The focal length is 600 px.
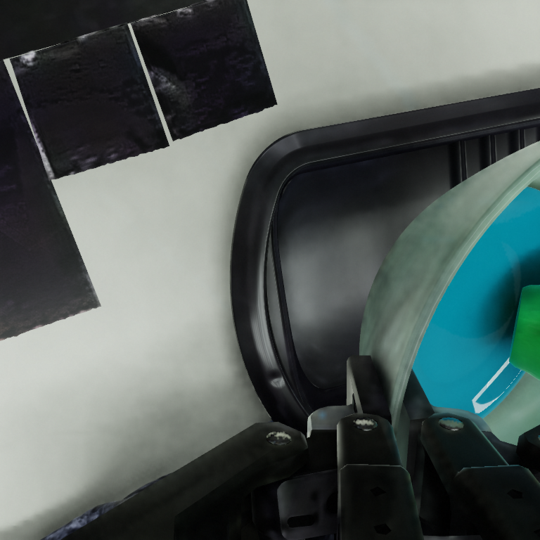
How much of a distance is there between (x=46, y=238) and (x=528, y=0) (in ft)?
0.831

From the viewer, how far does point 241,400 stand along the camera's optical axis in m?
0.298

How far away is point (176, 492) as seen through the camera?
10.2 centimetres

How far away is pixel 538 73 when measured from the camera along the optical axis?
0.304 m

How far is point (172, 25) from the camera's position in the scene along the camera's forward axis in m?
0.249

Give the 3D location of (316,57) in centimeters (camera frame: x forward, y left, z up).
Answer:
(27.0, -2.1, 9.5)

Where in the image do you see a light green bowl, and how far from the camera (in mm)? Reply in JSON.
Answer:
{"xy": [451, 233], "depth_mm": 145}

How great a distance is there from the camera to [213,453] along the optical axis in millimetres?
113

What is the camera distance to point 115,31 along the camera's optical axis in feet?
0.798

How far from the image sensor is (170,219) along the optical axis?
26.7cm

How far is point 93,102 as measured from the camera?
0.810 feet

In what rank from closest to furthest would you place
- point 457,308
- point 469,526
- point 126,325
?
point 469,526, point 457,308, point 126,325

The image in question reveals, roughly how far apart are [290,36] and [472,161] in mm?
111

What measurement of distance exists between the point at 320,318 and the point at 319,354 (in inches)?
0.74

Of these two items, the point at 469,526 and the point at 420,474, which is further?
the point at 420,474

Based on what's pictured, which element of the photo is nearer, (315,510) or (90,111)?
(315,510)

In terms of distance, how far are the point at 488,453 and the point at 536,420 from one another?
0.156 m

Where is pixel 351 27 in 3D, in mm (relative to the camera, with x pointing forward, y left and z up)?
(271, -37, 109)
